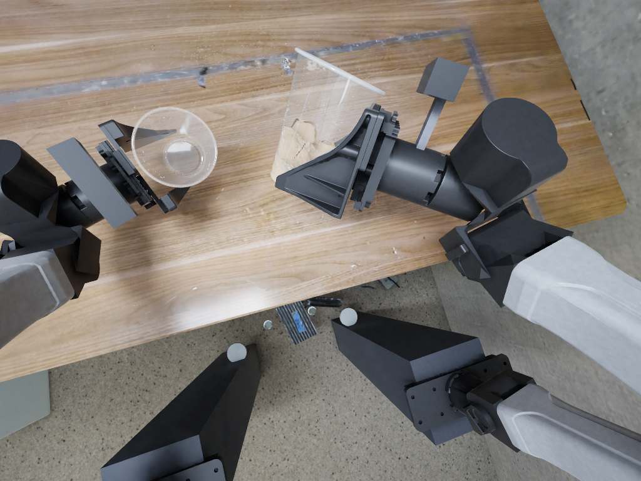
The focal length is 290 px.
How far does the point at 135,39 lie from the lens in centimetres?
55.0

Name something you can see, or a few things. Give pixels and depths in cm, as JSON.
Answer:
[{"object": "clear container", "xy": [191, 158], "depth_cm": 46.9}]

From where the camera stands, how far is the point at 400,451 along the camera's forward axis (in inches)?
50.65

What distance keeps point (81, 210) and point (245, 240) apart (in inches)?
8.90

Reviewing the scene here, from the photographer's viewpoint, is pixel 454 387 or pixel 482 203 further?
pixel 454 387

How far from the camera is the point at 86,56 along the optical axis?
532mm

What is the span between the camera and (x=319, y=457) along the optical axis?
4.074ft

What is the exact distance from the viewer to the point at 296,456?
1.231 m

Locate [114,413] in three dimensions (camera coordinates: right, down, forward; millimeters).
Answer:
(-837, 705, 1177)

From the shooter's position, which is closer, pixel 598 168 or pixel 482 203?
pixel 482 203

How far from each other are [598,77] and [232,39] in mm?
778

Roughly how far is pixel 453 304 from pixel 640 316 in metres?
1.248

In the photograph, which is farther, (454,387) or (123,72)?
(123,72)

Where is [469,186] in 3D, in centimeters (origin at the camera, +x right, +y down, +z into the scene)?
(12.9, -4.6, 25.0)

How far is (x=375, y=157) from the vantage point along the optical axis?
286 mm

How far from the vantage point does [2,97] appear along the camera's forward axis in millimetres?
499

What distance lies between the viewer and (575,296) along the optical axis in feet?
0.672

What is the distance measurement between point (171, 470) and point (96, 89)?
0.648 meters
